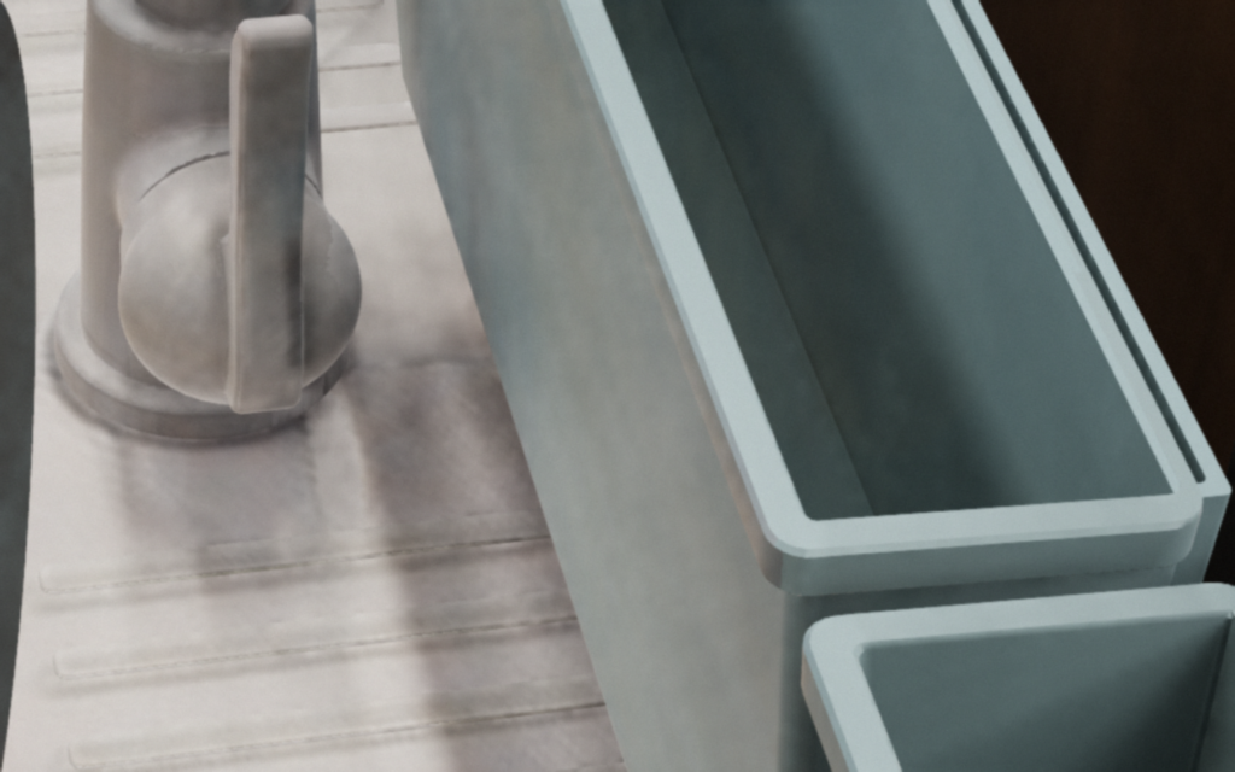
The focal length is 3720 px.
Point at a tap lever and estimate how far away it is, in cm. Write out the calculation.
Location: (250, 299)
Edges: (120, 242), (323, 203)
Apparent size = sqrt((323 - 120)**2 + (242 - 203)**2) = 207 px
True size ~ 3.2 cm
Distance = focal length * true size / apparent size = 3720 * 3.2 / 207 = 57.5 cm
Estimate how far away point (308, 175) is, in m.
0.57
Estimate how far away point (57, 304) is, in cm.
62.8
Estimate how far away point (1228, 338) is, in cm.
73.3
